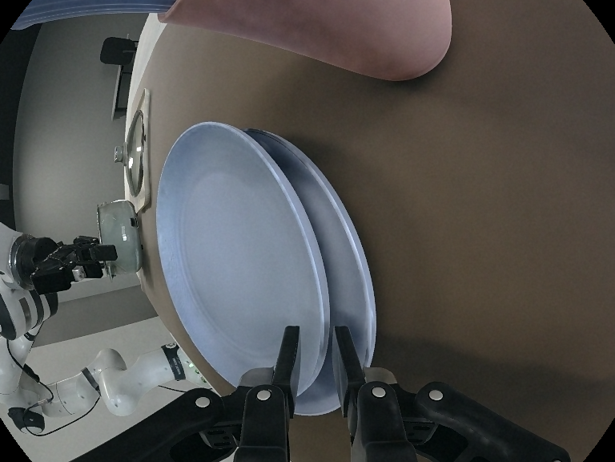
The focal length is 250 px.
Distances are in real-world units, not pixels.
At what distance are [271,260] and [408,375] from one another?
0.361 feet

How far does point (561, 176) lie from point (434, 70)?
2.84 inches

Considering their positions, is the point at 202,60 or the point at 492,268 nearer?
the point at 492,268

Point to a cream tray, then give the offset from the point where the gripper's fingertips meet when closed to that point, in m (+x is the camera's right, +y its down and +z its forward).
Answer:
(142, 203), offset (-0.445, -0.126, 0.448)

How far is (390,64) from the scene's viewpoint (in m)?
0.073

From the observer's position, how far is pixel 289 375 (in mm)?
72

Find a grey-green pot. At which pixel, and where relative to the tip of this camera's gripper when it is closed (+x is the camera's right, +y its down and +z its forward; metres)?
(129,246), offset (-0.521, -0.007, 0.481)

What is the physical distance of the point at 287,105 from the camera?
15.3 centimetres

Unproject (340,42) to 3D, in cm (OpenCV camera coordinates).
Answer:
(0.9, -5.4, 5.6)

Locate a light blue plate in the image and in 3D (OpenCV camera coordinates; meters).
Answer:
(239, 220), at (-0.048, -0.008, 0.168)

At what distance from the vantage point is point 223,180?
0.564 ft

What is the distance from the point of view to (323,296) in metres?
0.108

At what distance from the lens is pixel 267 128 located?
170 millimetres

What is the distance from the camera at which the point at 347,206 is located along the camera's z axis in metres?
0.133

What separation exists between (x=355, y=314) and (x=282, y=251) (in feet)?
0.183

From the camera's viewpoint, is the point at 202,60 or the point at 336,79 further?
the point at 202,60

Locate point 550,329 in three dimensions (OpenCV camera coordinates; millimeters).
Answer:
(106, 43, 64)

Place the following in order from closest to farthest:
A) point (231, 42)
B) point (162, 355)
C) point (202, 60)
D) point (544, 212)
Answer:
point (544, 212)
point (231, 42)
point (202, 60)
point (162, 355)

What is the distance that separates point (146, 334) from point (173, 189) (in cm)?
180.1

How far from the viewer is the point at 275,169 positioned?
111 millimetres

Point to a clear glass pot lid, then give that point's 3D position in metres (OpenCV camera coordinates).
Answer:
(134,160), at (-0.410, -0.166, 0.470)
